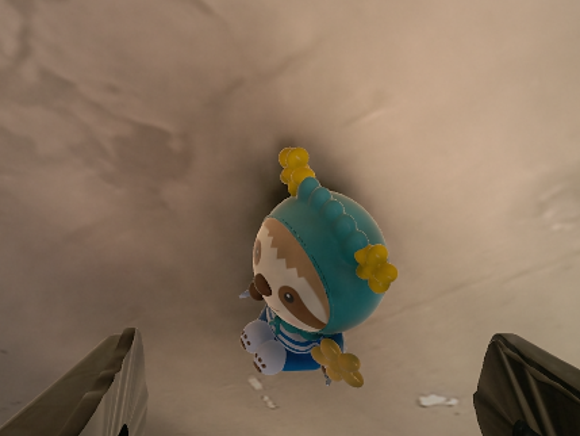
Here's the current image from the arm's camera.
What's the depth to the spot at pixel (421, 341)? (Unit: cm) about 13.9 centimeters
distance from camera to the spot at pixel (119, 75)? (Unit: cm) about 9.8 centimeters
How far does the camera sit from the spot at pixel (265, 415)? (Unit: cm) about 15.9 centimeters
